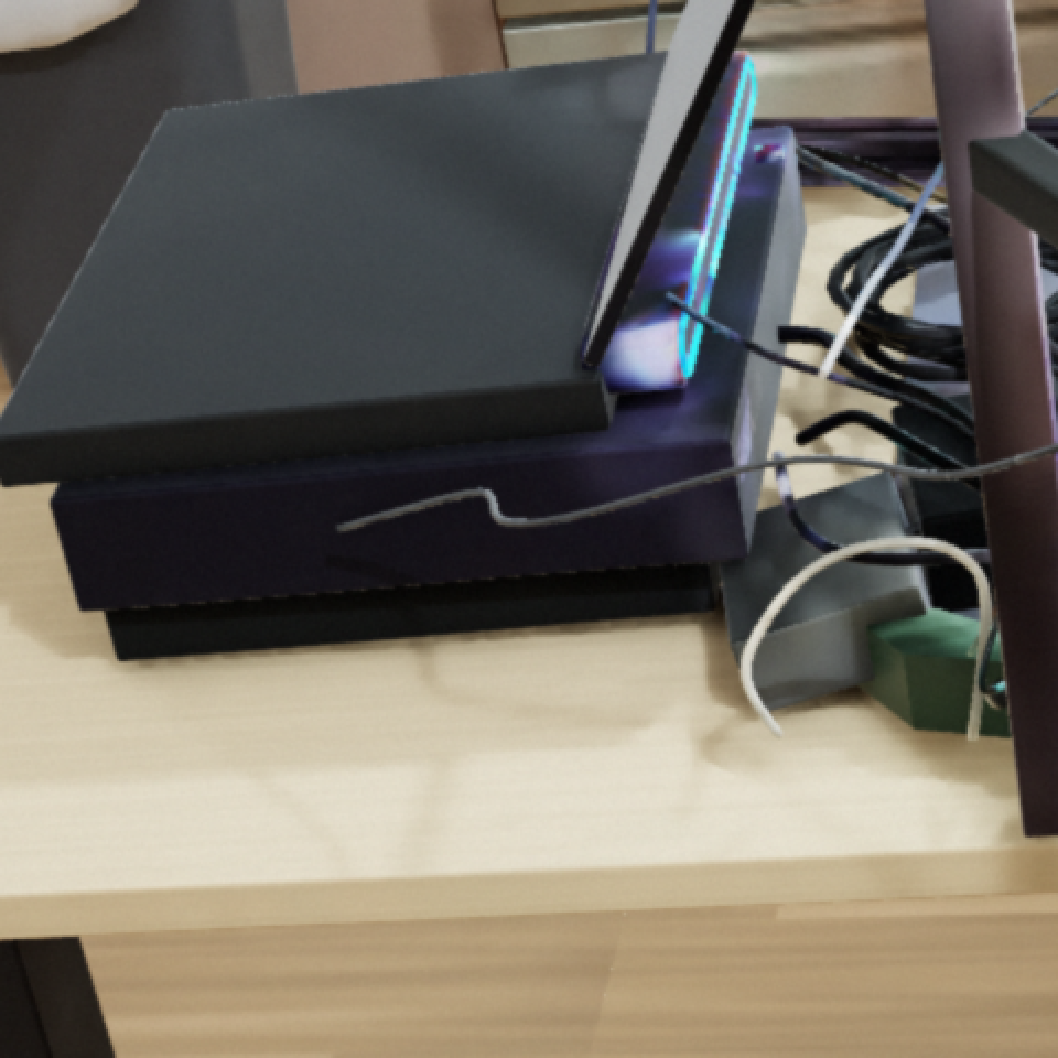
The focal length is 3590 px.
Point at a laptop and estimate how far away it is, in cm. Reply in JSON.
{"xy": [483, 325], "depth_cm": 167.7}
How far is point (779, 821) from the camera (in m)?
1.527
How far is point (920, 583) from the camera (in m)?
1.586
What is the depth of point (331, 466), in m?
1.649
